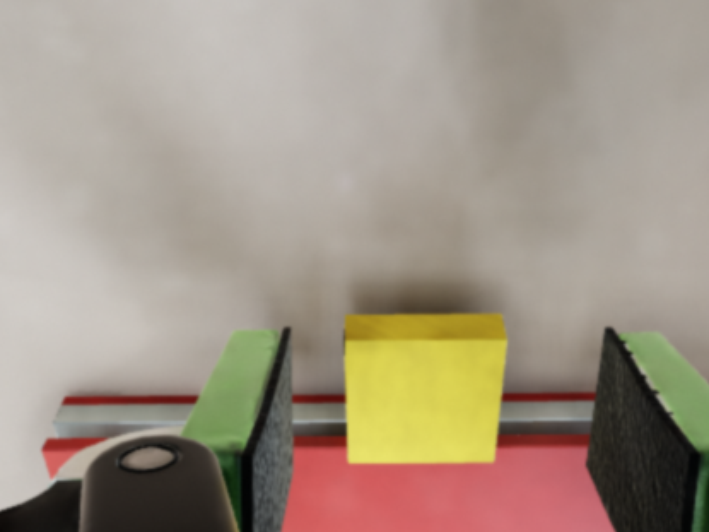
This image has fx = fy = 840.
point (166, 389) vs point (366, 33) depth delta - 4 cm
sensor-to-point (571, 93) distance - 12 cm
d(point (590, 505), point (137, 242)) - 9 cm
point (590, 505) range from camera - 14 cm
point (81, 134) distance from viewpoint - 12 cm
